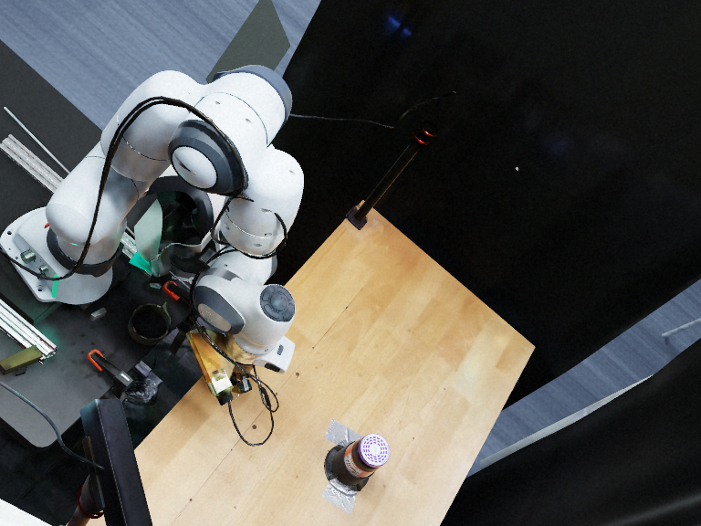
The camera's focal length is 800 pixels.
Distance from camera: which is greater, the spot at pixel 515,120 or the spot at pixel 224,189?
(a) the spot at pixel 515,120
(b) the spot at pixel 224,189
a
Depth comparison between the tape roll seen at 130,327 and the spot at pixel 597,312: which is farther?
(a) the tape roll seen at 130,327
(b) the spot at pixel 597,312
b
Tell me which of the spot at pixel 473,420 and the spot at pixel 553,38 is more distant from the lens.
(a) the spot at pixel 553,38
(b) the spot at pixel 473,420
b
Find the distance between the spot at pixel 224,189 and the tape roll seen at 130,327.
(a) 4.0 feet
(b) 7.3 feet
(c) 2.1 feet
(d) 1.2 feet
c
